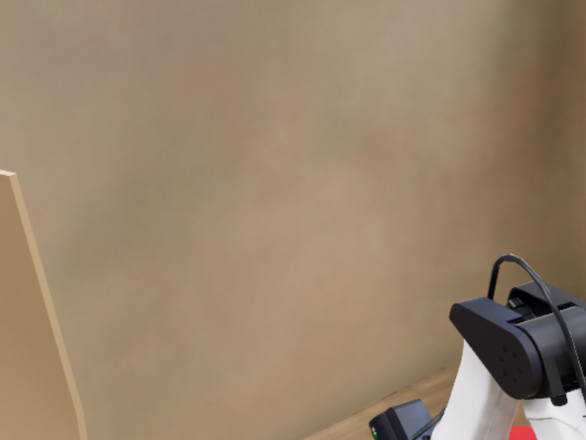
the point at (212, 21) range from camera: 2.04 m.
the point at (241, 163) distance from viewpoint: 2.11 m.
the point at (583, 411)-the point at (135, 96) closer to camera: The point at (583, 411).
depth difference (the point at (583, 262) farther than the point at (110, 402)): 0.66 m.
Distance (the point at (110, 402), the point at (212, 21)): 0.48 m.
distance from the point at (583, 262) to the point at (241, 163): 0.78 m.
